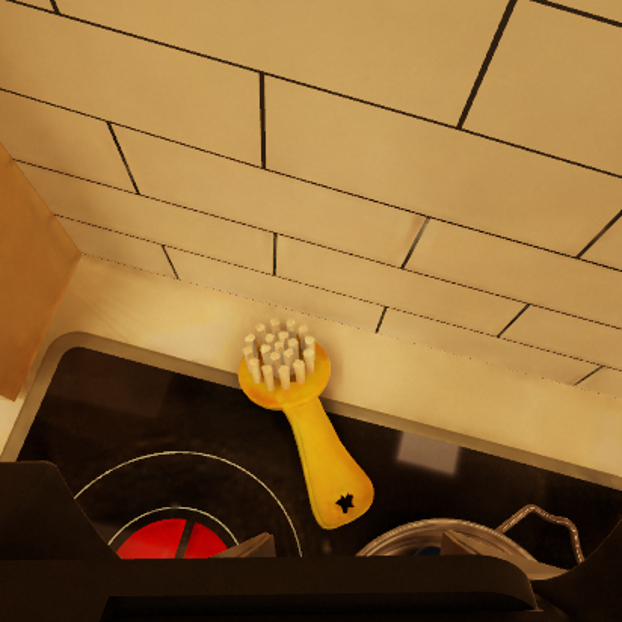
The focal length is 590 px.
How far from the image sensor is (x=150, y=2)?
138mm

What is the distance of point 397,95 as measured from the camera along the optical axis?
0.140 m

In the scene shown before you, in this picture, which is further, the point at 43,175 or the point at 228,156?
the point at 43,175

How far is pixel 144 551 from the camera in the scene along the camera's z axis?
0.238 metres

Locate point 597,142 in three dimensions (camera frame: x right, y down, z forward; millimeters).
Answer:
(67, -39, 134)

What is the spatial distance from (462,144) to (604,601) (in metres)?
0.115

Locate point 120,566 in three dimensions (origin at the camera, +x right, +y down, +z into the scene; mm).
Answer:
(-13, 18, 41)

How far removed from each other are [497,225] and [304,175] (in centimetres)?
6.0

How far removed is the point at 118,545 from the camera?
239mm

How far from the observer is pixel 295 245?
0.223m

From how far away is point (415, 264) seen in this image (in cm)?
21.0

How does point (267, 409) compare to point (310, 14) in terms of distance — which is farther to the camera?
point (267, 409)

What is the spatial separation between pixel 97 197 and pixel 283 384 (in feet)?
0.333

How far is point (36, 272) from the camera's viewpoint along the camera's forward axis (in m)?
0.256

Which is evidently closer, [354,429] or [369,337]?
[354,429]

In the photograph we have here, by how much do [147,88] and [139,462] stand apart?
0.503 feet

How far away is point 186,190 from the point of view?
0.209 meters
